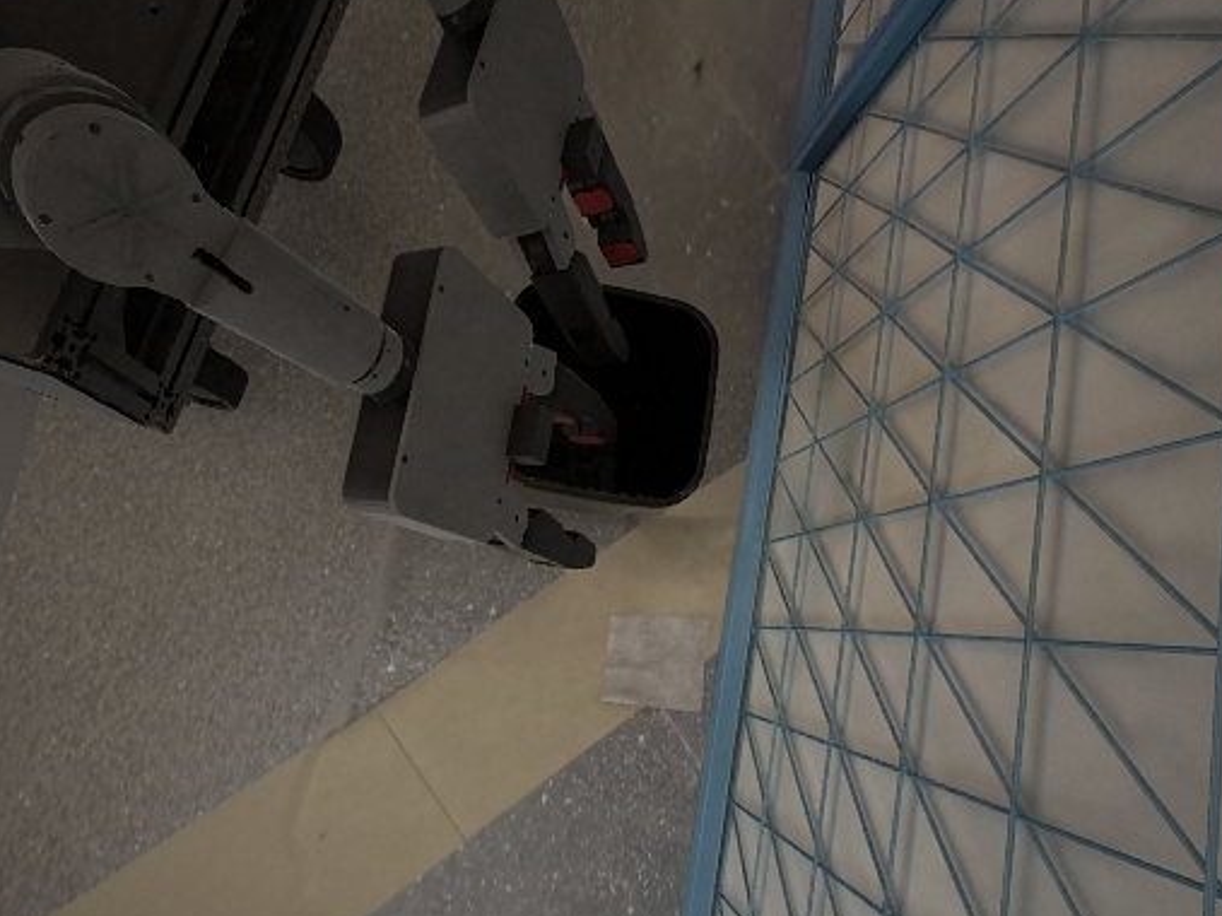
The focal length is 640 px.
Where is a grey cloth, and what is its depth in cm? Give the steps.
Position in the image: (651, 649)
Endpoints: (605, 654), (703, 665)
Apparent span = √((703 - 605)² + (665 - 654)²) = 99 px
True span ≈ 13.5 cm
Distance from the camera = focal length × true span / apparent span = 640 × 13.5 / 99 = 87.3 cm
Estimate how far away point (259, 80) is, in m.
0.591
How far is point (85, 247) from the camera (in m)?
0.250
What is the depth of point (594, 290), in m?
0.573
